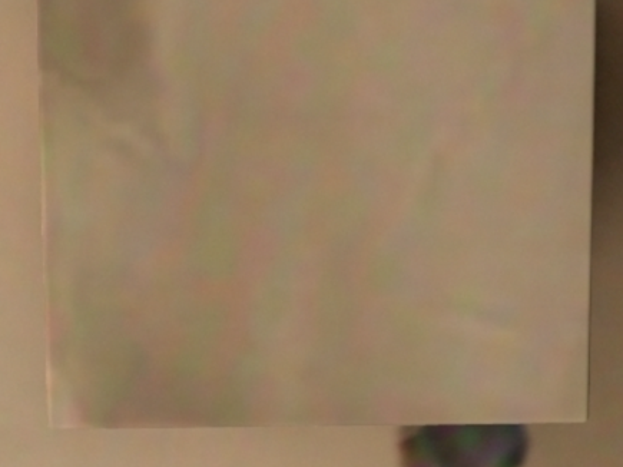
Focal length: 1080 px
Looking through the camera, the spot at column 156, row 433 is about 17.8 cm away.
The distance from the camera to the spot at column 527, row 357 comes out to 11.8 cm.
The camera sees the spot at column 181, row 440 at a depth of 17.8 cm.
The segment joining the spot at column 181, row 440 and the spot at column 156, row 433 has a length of 0.4 cm.
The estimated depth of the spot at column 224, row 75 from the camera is 11.3 cm.
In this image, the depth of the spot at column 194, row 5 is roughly 11.3 cm.
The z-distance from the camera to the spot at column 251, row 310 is 11.6 cm.
